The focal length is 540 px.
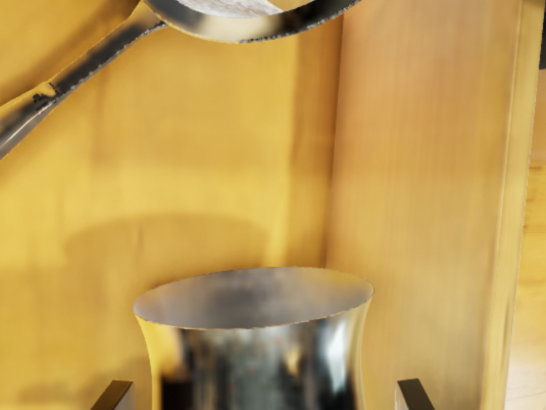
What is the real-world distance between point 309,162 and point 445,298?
82mm

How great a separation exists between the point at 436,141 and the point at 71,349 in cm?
14.3

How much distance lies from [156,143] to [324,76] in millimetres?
78

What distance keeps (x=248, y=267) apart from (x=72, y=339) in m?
0.070

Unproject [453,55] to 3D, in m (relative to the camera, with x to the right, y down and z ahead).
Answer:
(0.059, -0.048, 0.175)

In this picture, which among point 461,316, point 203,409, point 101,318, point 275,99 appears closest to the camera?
point 203,409

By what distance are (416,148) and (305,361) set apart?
87 millimetres

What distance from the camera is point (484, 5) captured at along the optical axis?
0.165 metres

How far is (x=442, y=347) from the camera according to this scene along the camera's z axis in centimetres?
17.6

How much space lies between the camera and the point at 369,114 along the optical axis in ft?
0.698

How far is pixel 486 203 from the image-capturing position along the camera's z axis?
0.162 m

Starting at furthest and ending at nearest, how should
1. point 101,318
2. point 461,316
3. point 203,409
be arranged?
point 101,318, point 461,316, point 203,409

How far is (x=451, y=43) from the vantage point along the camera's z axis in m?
0.176

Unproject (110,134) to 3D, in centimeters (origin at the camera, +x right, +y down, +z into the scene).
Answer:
(-5.6, -2.4, 18.9)

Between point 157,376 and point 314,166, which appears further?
point 314,166

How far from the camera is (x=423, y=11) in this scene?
18.8 centimetres

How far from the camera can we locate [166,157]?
0.653 feet

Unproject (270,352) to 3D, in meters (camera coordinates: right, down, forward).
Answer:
(0.000, 0.037, 0.138)

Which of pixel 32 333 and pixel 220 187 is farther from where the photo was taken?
pixel 220 187

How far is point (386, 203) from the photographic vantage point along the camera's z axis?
203 millimetres

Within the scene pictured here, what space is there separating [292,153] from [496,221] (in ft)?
0.299

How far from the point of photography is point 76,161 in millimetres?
184

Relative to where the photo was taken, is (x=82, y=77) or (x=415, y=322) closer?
(x=82, y=77)
